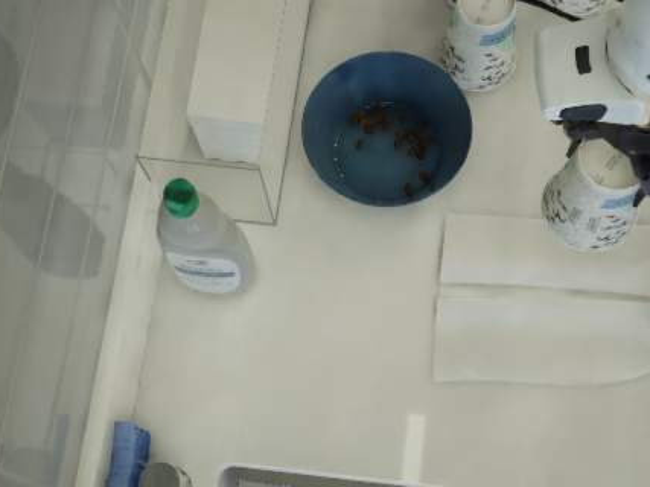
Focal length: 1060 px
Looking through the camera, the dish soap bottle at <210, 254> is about 38.7 inches away.
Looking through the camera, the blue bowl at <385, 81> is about 45.0 inches away.
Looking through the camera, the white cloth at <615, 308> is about 42.5 inches away.
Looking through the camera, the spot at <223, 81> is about 41.6 inches away.
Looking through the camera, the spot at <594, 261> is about 43.1 inches away.
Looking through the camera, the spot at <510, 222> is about 44.0 inches away.
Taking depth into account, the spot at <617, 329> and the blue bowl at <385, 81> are 14.0 inches apart.
